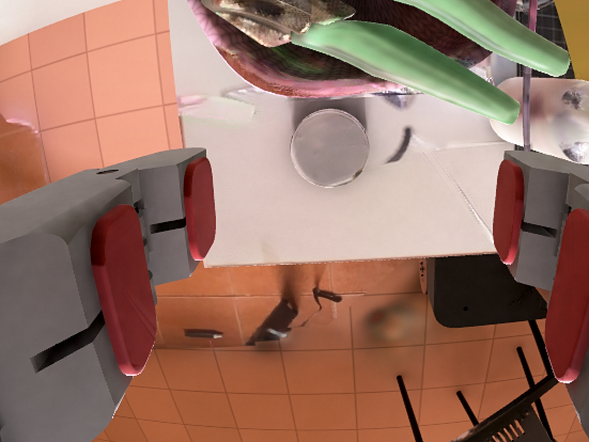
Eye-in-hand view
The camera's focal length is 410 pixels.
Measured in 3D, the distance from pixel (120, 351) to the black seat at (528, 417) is 103 cm.
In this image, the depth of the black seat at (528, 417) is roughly 79 cm.
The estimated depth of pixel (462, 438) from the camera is 83 cm.
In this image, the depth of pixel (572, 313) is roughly 6 cm.
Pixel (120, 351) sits 7 cm from the camera.
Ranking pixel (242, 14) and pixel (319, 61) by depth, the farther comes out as pixel (319, 61).
